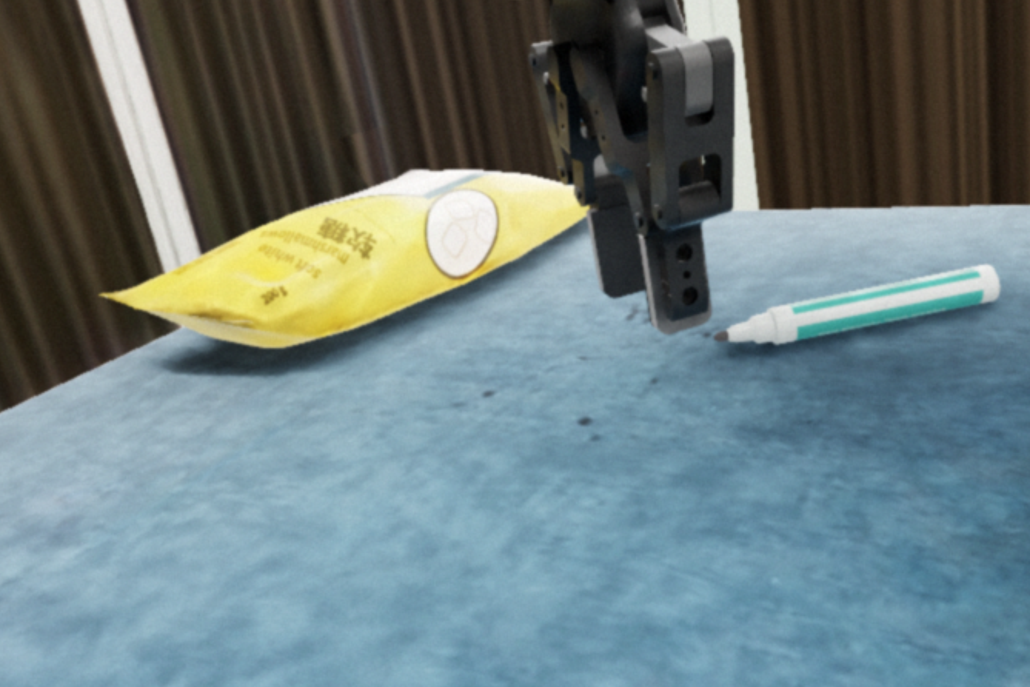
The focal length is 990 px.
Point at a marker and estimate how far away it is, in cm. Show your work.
Pixel: (881, 310)
Opposite edges: (714, 338), (999, 280)
Size in the image = sqrt((999 - 714)**2 + (338 - 280)**2) = 291 px
Real size ~ 13.1 cm
Depth = focal length * real size / size in the image = 990 * 13.1 / 291 = 44.6 cm
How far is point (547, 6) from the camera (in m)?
1.071
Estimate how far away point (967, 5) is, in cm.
124.8
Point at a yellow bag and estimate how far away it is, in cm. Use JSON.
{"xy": [262, 270], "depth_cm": 50.8}
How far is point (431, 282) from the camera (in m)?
0.582
